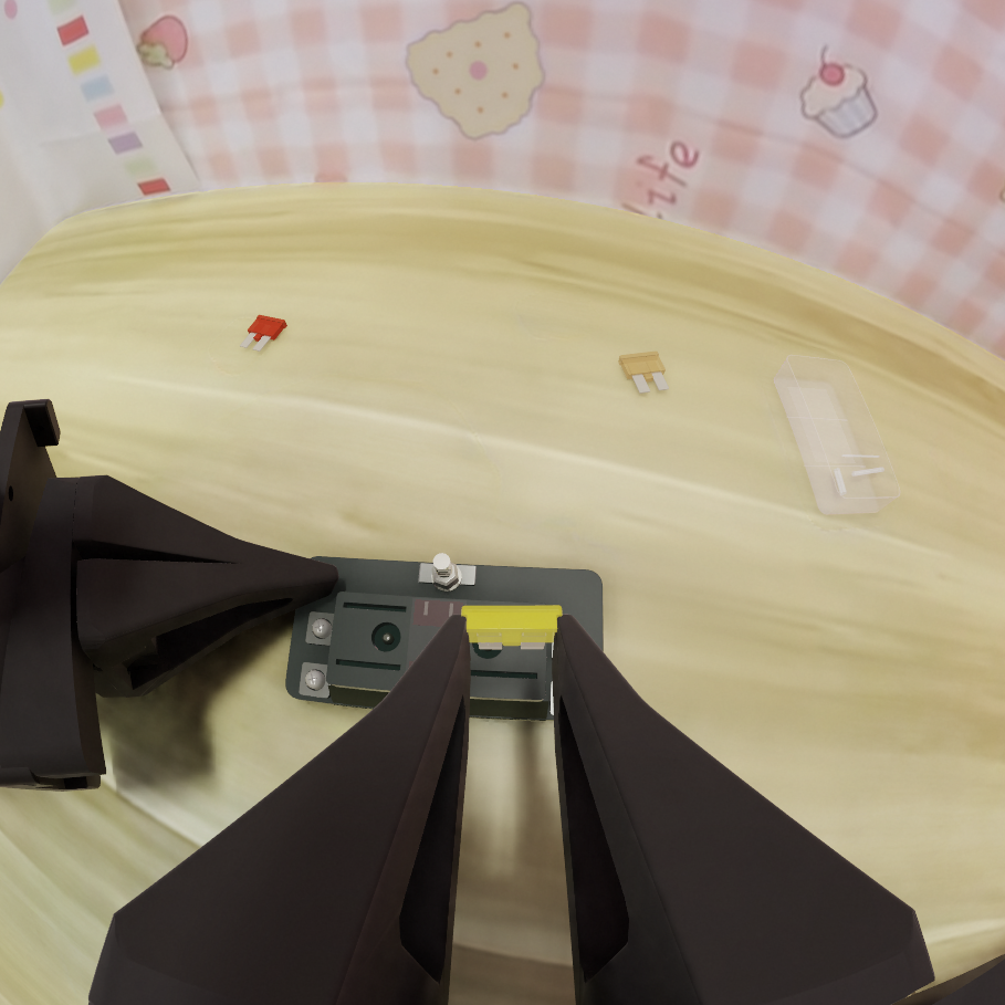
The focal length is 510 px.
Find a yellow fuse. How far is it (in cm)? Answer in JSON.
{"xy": [530, 630], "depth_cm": 8.9}
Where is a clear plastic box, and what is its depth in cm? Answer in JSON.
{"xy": [828, 441], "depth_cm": 19.3}
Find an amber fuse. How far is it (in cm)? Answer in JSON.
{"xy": [641, 373], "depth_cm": 19.9}
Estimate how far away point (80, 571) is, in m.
0.09
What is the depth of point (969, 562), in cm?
17.2
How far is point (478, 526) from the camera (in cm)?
17.5
